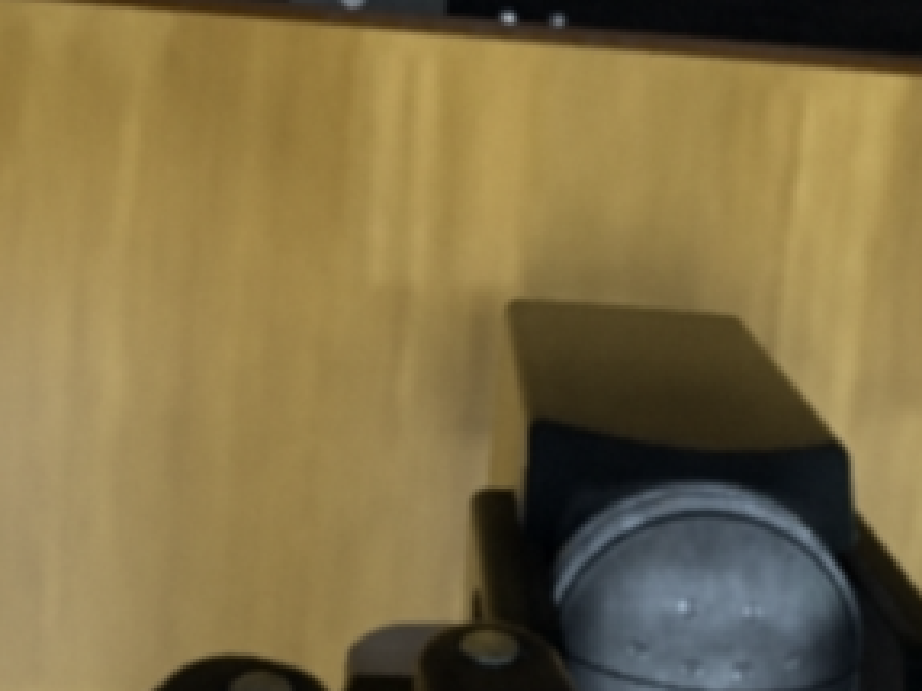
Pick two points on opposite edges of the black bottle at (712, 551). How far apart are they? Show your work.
Real size ≈ 2.9 cm
Edge pixels: (543, 551), (840, 551)
Apparent size = 840 - 543 = 297 px
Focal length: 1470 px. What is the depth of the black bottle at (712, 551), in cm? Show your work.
Distance from the camera = focal length * real size / apparent size = 1470 * 2.9 / 297 = 14.4 cm
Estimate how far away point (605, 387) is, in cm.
16.4
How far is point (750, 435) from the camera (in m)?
0.15
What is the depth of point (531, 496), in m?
0.15
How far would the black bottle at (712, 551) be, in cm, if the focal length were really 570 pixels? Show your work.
Distance from the camera = focal length * real size / apparent size = 570 * 2.9 / 297 = 5.6 cm
